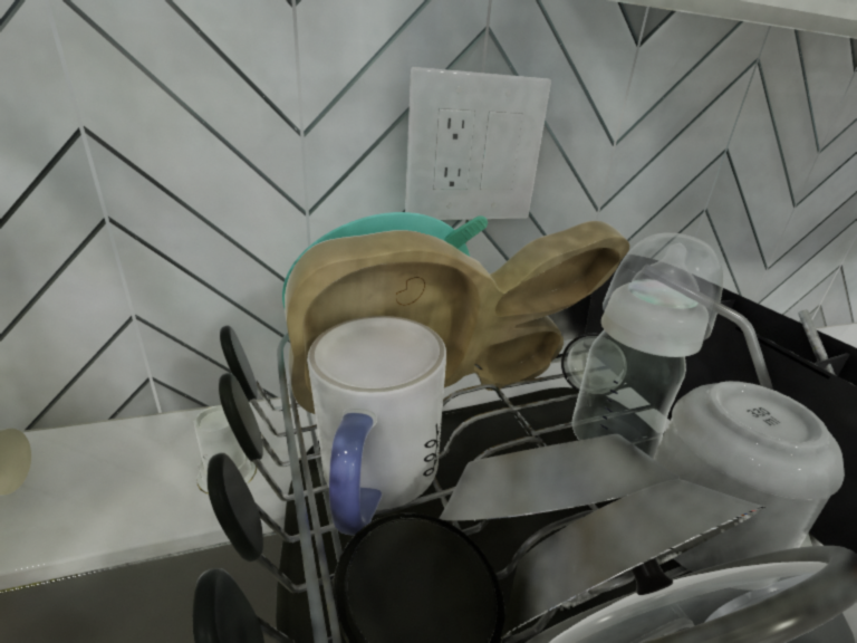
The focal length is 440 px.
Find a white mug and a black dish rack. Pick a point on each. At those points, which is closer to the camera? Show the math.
White mug: pixel (398, 438), depth ≈ 24.9 cm
Black dish rack: pixel (315, 575), depth ≈ 17.2 cm
Depths: 17.2 < 24.9
Closer: black dish rack
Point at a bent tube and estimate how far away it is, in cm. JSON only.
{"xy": [750, 329], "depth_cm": 26.2}
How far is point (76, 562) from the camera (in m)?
0.299
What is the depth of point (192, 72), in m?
0.314
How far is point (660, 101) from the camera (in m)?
0.435
